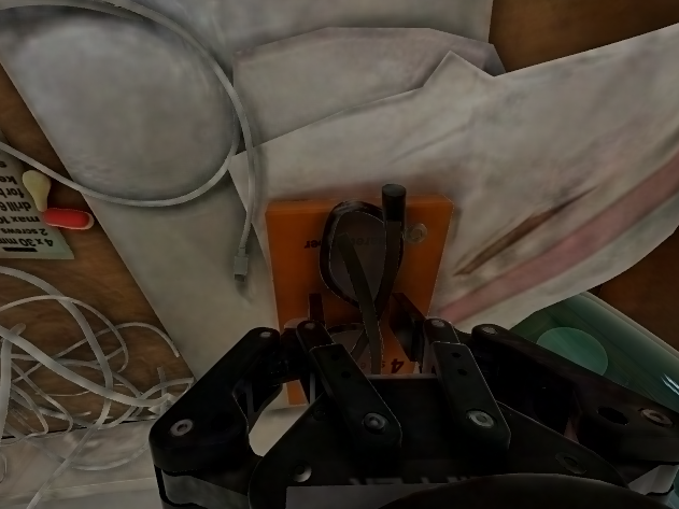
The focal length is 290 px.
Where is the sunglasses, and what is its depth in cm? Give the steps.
Location: (367, 238)
Edge pixels: (319, 269), (394, 281)
Size in pixels = √((394 − 319)² + (281 − 269)²) = 76 px
Real size ≈ 3.8 cm
Depth = focal length × real size ÷ size in pixels = 290 × 3.8 ÷ 76 = 14.5 cm
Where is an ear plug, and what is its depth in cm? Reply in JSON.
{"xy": [36, 179], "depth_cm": 15.5}
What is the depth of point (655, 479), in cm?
7.2
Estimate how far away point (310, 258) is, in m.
0.159
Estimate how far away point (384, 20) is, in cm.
12.2
